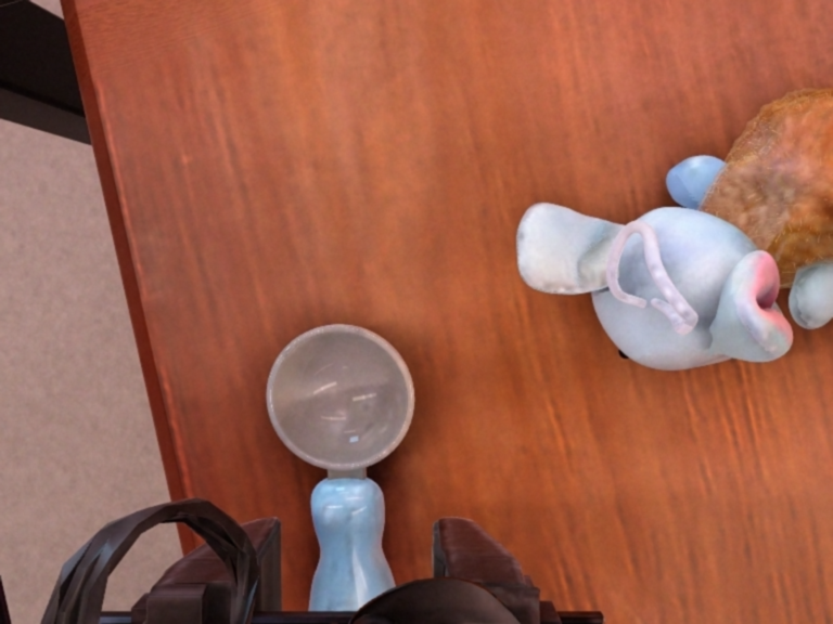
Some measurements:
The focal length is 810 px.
**Could you say whether pixel (704, 150) or pixel (489, 503) is closer to the end effector tips?**
pixel (489, 503)

**How far should the hand move laterally to line up with pixel (524, 25)? Report lengths in meters. Round it.**
0.04 to the right

**Relative to the claw's center line in the wrist camera, how far up or down is pixel (524, 25)? Report lengths in meters. Round it.**
0.13 up

